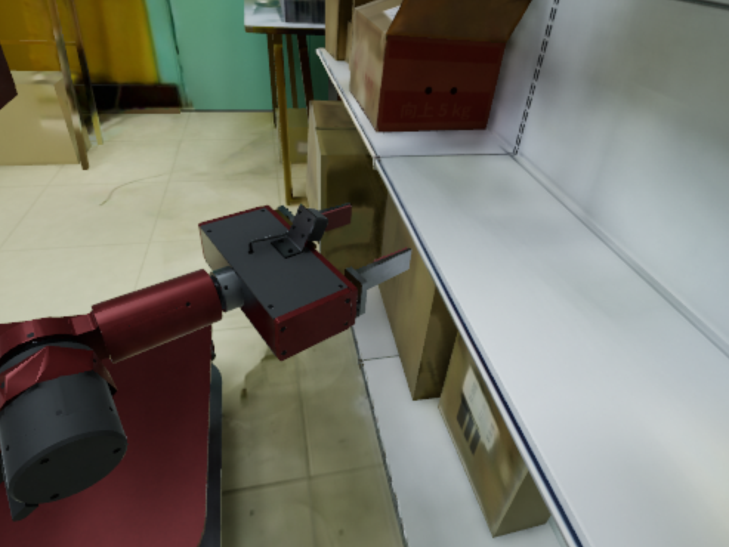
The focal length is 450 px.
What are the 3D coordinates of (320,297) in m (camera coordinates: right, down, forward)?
(-0.034, 0.017, 0.363)

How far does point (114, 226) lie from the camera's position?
1.805m

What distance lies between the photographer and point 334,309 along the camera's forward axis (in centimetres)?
37.1

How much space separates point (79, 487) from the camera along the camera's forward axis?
0.294 metres

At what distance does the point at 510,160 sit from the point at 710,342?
1.568ft

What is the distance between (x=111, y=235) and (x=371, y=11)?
1.334 m

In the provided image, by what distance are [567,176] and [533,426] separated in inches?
19.17

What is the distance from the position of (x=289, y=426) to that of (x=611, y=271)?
2.833 ft

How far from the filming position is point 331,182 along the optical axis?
118.9cm

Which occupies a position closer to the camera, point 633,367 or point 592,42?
point 633,367

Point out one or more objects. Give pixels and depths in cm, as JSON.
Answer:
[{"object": "brown open cardboard box", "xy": [334, 19], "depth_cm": 133.6}, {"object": "large open cardboard box", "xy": [405, 77], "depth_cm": 86.8}]

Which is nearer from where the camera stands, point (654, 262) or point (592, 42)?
point (654, 262)

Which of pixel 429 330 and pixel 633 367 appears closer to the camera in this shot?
pixel 633 367

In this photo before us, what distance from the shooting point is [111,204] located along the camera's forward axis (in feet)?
6.332

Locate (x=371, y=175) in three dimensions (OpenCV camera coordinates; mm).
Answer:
(24, -271, 1194)

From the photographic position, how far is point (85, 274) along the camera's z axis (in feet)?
5.172

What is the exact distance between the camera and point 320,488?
3.481 feet

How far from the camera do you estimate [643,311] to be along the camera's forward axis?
1.763ft
